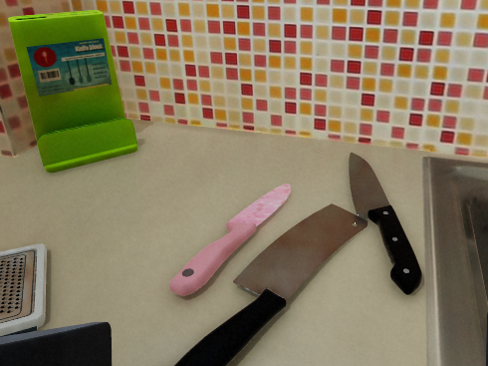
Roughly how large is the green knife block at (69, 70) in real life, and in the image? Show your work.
Physical size ≈ 21.8 cm
Endpoints: (55, 13), (92, 162)
Apparent size = sqrt((92 - 55)^2 + (162 - 13)^2) = 154 px
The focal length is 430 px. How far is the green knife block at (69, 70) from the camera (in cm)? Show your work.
Depth = focal length * physical size / apparent size = 430 * 21.8 / 154 = 60.9 cm
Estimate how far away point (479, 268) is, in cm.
44.5
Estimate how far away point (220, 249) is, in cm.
43.5
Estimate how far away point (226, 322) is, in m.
0.353
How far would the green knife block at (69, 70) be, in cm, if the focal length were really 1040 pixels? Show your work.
Depth = focal length * physical size / apparent size = 1040 * 21.8 / 154 = 147.2 cm
